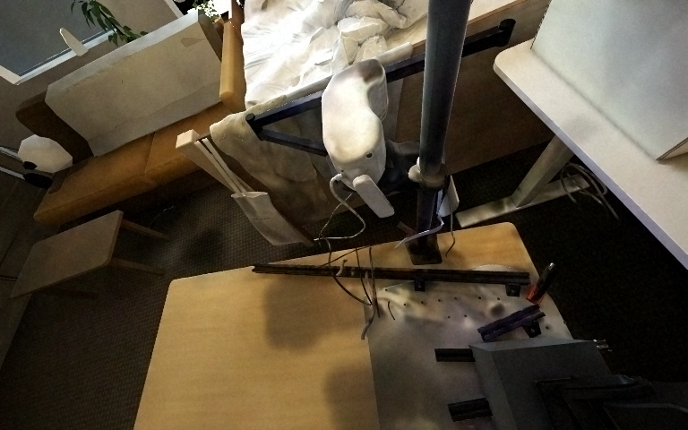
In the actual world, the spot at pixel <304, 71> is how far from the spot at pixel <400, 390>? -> 140.0 cm.
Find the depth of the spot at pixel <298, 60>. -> 126.9 cm.
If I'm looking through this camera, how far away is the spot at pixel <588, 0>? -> 44.0 cm.
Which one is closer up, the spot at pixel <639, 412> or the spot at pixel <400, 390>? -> The spot at pixel <639, 412>.
